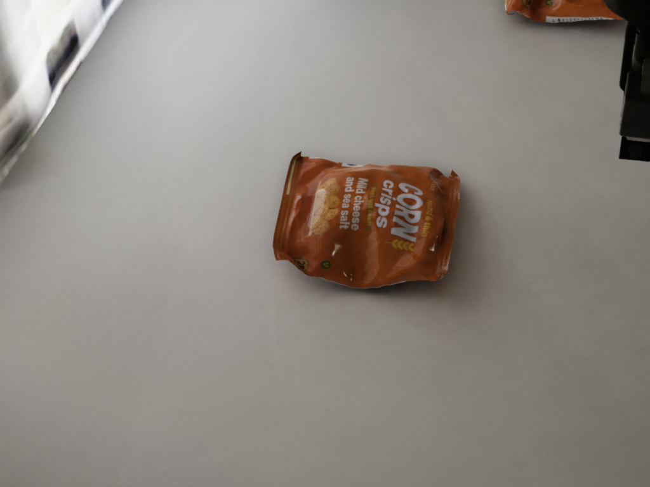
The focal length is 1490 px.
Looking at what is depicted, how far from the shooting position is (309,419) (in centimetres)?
113.8

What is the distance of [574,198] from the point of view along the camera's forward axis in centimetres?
127.5

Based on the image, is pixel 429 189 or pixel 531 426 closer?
pixel 531 426

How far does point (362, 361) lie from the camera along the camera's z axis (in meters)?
1.172

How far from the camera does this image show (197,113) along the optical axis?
1.374m

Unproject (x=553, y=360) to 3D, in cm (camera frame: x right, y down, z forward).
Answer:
(17.8, 9.1, 116.2)

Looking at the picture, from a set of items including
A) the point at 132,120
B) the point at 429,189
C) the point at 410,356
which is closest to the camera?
the point at 410,356

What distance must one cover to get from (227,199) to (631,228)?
0.345 m

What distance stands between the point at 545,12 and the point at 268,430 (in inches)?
20.60

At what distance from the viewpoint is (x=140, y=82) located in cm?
140.8

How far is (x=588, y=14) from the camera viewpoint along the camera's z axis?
1.399m

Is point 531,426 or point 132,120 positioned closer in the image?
point 531,426

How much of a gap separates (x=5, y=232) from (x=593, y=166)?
51.3cm

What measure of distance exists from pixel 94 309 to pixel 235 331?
0.394 ft

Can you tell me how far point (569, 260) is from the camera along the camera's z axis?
1.229m

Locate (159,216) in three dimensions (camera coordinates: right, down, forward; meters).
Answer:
(-0.143, -0.023, 1.290)

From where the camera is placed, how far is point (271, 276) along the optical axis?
4.058 feet

